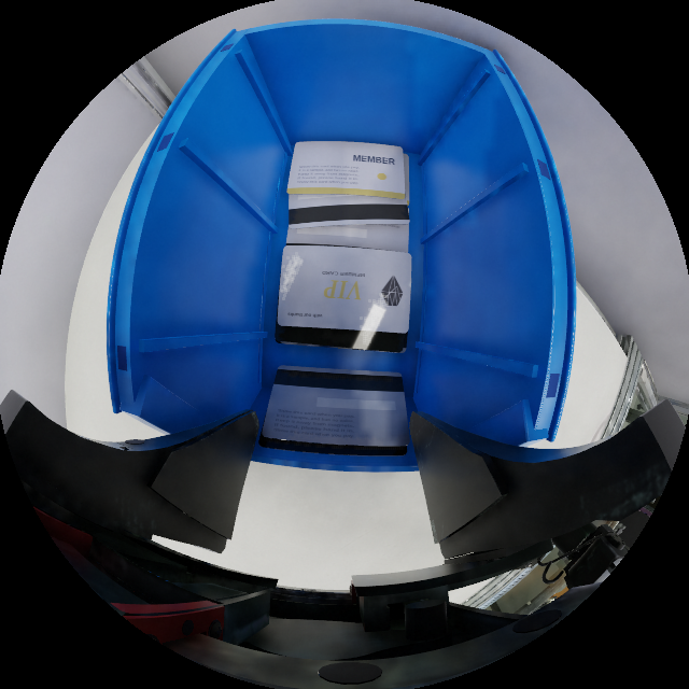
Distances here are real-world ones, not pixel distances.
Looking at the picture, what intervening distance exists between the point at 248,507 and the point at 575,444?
372 millimetres

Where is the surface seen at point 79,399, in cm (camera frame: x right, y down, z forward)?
(-34.7, 7.2, 17.2)

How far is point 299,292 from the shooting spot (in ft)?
0.50

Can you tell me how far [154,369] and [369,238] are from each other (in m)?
0.15

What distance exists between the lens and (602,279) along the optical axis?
0.521 feet

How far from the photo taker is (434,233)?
0.14m

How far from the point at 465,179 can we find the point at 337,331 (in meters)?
0.12

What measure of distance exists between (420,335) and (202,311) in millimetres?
135

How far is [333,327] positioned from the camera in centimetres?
15.4

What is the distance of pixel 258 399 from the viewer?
157mm

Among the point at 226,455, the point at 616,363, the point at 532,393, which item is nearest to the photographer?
the point at 532,393

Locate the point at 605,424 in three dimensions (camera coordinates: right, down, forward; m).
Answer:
(0.361, 0.111, 0.179)

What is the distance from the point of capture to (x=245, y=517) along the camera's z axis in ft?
0.59

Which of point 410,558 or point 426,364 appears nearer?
point 426,364

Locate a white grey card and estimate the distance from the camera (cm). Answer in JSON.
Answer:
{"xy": [350, 398], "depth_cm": 14.8}

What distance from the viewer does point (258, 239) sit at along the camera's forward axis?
0.14 m

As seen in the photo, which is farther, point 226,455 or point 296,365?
point 296,365

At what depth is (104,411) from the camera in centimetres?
17.2
